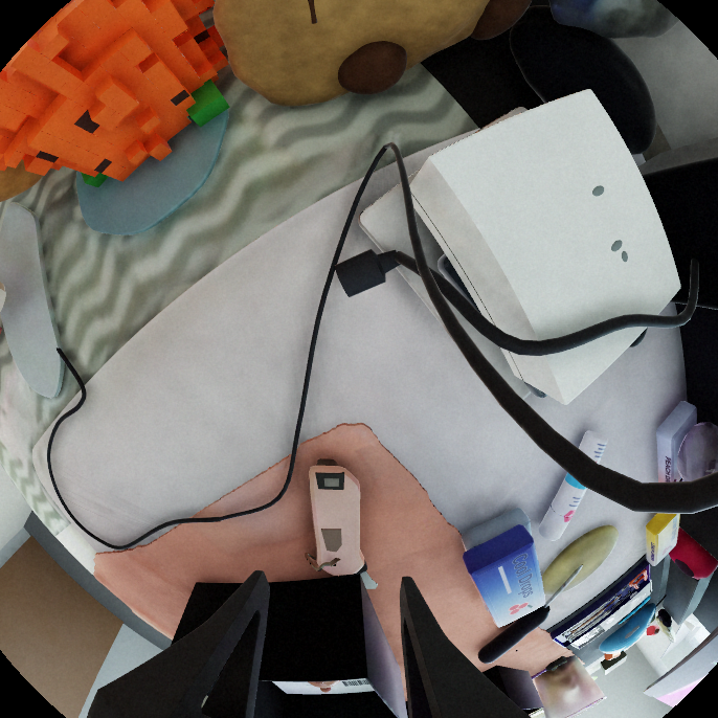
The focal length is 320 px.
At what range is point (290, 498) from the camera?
0.482 ft

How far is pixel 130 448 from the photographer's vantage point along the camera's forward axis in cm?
14.1

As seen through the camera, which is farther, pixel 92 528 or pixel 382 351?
pixel 92 528

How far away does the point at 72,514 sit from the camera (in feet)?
0.499

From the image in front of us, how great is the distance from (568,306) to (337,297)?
0.087m

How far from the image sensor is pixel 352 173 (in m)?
0.118

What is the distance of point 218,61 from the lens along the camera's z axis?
87mm

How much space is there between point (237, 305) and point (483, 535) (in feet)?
0.562

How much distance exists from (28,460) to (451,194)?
30.9cm

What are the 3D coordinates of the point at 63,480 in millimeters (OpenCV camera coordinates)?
(-209, 85, 145)

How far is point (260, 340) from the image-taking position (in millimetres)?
131

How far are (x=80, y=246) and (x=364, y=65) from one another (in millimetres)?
159

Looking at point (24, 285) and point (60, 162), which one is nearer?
point (60, 162)

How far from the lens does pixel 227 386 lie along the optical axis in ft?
0.444

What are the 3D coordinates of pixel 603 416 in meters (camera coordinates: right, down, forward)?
(0.145, 0.034, 0.149)

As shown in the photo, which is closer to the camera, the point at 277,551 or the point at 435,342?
the point at 435,342

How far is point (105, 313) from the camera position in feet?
0.409

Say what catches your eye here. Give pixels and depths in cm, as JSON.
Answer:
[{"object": "white tube", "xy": [565, 510], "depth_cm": 14.3}]
